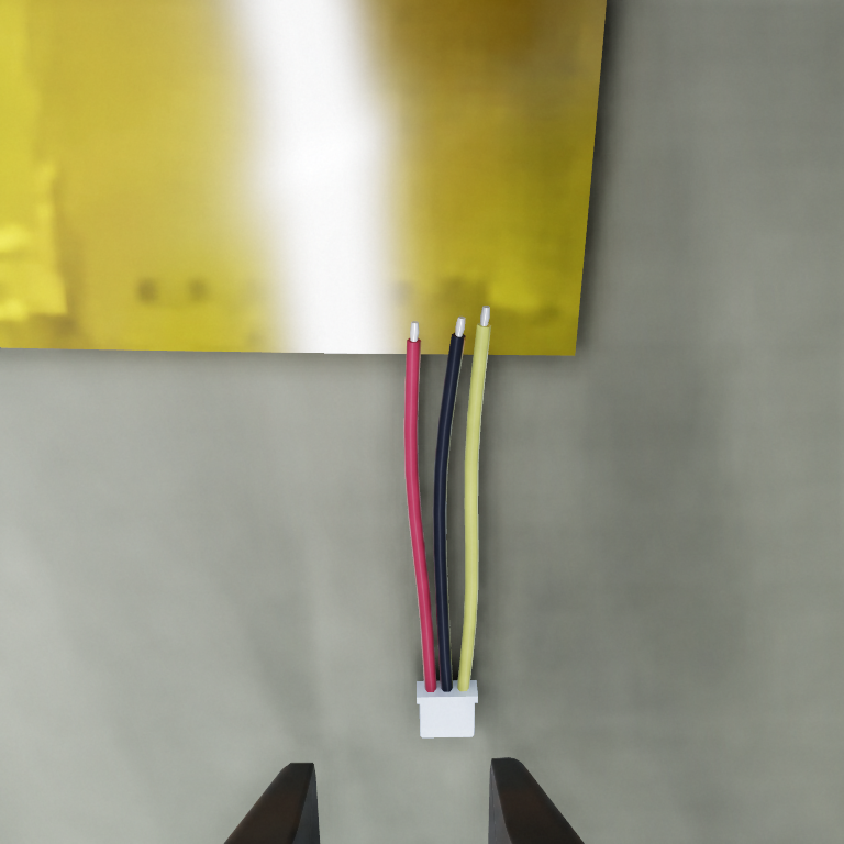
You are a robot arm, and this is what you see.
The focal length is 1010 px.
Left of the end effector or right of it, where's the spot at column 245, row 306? Left.
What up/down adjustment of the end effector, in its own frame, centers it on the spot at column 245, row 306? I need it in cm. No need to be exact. 5 cm up.
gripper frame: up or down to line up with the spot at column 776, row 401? Up.
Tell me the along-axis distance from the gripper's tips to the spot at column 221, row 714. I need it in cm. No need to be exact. Roughly 1 cm.
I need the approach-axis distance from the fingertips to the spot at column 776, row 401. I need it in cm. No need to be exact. Roughly 1 cm.
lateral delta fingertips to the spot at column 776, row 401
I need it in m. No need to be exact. 0.04 m to the right.
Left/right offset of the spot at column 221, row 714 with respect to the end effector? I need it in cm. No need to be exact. 2 cm to the left.
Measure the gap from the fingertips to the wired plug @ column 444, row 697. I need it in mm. Roughly 12 mm.
